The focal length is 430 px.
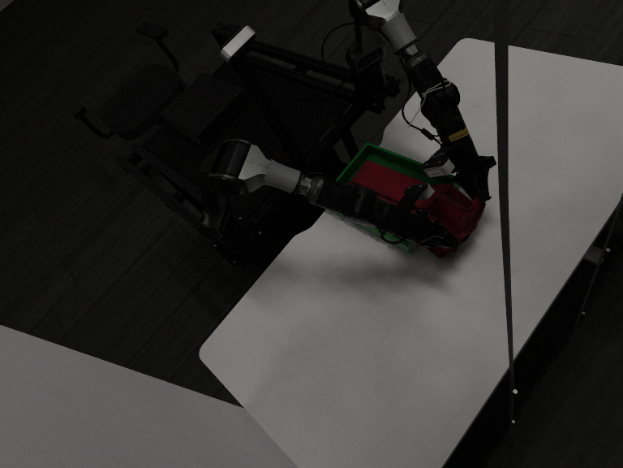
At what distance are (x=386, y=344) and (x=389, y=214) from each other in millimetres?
293

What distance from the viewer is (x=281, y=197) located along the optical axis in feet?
4.234

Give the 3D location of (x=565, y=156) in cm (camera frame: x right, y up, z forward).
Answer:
(58.8, 17.9, 100.1)

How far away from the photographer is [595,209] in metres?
0.916

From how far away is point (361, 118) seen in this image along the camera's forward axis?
2381 millimetres

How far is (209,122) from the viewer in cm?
146.0

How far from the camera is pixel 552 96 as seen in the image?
1098 millimetres

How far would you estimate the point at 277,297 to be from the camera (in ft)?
3.585

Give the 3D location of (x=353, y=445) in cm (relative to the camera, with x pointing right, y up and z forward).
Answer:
(8.3, -41.7, 85.5)

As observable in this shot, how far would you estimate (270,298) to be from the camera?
1100 mm

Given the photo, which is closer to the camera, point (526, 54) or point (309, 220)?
point (526, 54)

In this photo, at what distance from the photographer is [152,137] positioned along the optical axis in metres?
1.664

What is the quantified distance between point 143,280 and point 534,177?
200.9 cm

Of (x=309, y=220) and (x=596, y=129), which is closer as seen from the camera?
(x=596, y=129)

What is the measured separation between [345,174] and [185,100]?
2.499 feet

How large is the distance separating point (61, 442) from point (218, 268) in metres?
1.824

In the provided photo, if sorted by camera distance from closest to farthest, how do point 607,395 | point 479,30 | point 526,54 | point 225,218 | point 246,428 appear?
point 246,428 < point 225,218 < point 526,54 < point 607,395 < point 479,30

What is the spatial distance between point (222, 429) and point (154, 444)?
24.4 cm

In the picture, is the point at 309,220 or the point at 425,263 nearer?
the point at 425,263

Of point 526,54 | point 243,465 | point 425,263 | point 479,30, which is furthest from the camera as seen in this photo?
point 479,30

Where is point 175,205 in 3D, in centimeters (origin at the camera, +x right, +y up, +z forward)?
(-43.5, 9.2, 138.6)

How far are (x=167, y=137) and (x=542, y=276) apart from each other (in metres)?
1.334

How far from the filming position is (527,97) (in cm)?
112.3
